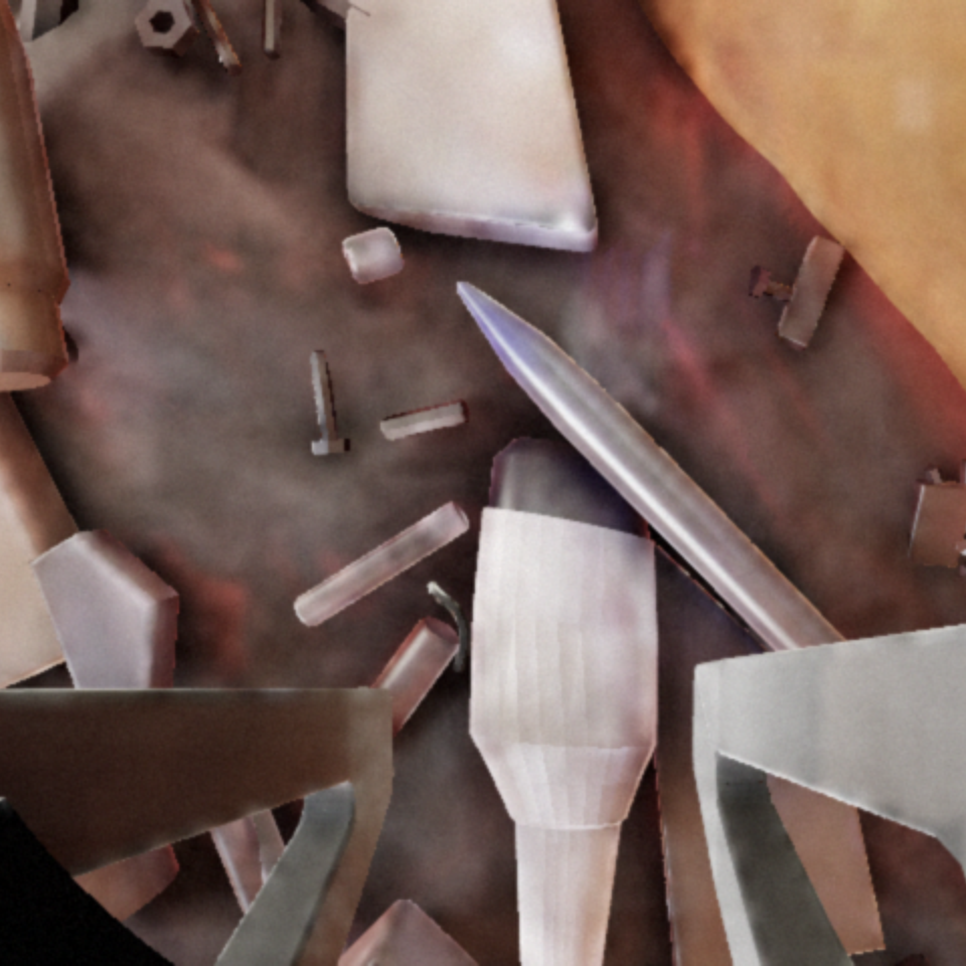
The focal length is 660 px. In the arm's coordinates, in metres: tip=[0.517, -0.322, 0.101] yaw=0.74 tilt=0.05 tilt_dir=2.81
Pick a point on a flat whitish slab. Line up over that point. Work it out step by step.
Flat whitish slab: pixel (473, 141)
Going straight down, the gripper lands at: (556, 666)
Offset right in the picture ~ -0.013 m
Offset up in the picture ~ 0.089 m
Picture right, in the arm's axes = (cos(yaw), sin(yaw)) = (cos(0.74), sin(0.74)) = (0.738, 0.674)
Picture up, in the arm's axes = (-sin(yaw), cos(yaw)) = (-0.674, 0.738)
Move = offset right * picture right + offset up * picture up = -0.013 * (0.738, 0.674) + 0.089 * (-0.674, 0.738) = (-0.070, 0.057) m
Target = tip + move = (0.517, -0.322) + (-0.070, 0.057) = (0.447, -0.265) m
Distance to move = sqrt((-0.070)**2 + 0.057**2) = 0.090 m
Lined up already (within 0.02 m)? 0.090 >= 0.02, so no
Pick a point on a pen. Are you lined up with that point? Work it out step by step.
Pen: pixel (757, 604)
Going straight down, the gripper lands at: (556, 666)
Offset right in the picture ~ 0.031 m
Offset up in the picture ~ 0.015 m
Picture right, in the arm's axes = (cos(yaw), sin(yaw)) = (cos(0.74), sin(0.74)) = (0.738, 0.674)
Picture up, in the arm's axes = (-sin(yaw), cos(yaw)) = (-0.674, 0.738)
Move = offset right * picture right + offset up * picture up = 0.031 * (0.738, 0.674) + 0.015 * (-0.674, 0.738) = (0.013, 0.032) m
Target = tip + move = (0.517, -0.322) + (0.013, 0.032) = (0.530, -0.290) m
Distance to move = sqrt(0.013**2 + 0.032**2) = 0.035 m
Lined up (within 0.02 m)? 0.035 >= 0.02, so no
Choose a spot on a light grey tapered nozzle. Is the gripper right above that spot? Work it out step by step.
Light grey tapered nozzle: pixel (568, 546)
Going straight down, the gripper lands at: (556, 666)
Offset right in the picture ~ 0.002 m
Offset up in the picture ~ 0.023 m
Picture right, in the arm's axes = (cos(yaw), sin(yaw)) = (cos(0.74), sin(0.74)) = (0.738, 0.674)
Picture up, in the arm's axes = (-sin(yaw), cos(yaw)) = (-0.674, 0.738)
Move = offset right * picture right + offset up * picture up = 0.002 * (0.738, 0.674) + 0.023 * (-0.674, 0.738) = (-0.014, 0.018) m
Target = tip + move = (0.517, -0.322) + (-0.014, 0.018) = (0.503, -0.304) m
Distance to move = sqrt((-0.014)**2 + 0.018**2) = 0.023 m
Lined up (within 0.02 m)? 0.023 >= 0.02, so no
